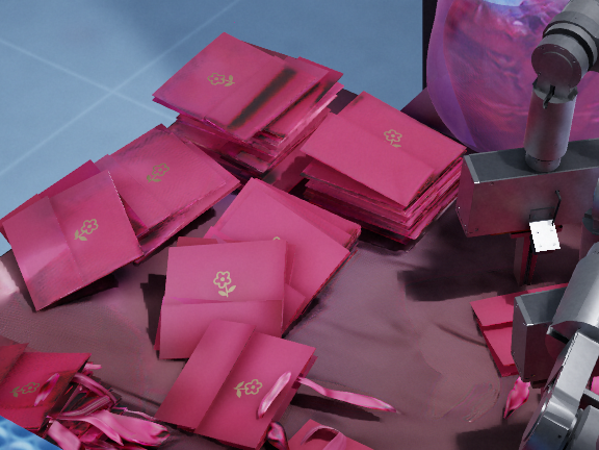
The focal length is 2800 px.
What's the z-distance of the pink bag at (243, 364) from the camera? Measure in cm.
~298 cm
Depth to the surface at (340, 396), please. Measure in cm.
~295 cm
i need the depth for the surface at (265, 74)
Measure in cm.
~327 cm
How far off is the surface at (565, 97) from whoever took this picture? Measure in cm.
~290 cm
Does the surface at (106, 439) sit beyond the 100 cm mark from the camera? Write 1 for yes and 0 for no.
1
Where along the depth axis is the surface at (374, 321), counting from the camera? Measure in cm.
~307 cm
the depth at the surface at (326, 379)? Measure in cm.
~300 cm
